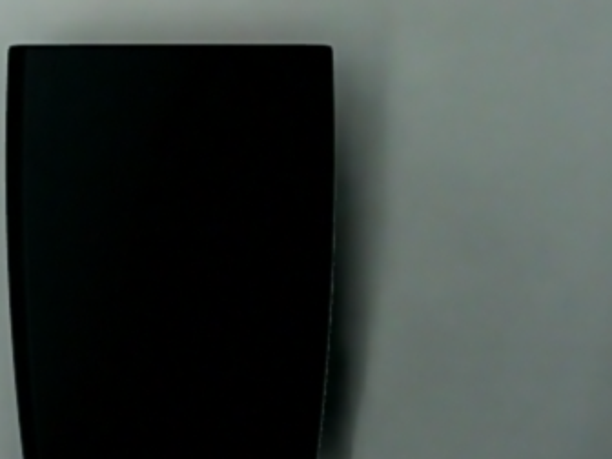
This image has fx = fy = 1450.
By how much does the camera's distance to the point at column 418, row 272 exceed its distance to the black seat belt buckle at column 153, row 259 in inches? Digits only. 1.4
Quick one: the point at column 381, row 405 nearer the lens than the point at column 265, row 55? Nope
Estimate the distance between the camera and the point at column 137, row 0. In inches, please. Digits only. 9.6
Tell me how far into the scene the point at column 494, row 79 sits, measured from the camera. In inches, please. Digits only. 9.8
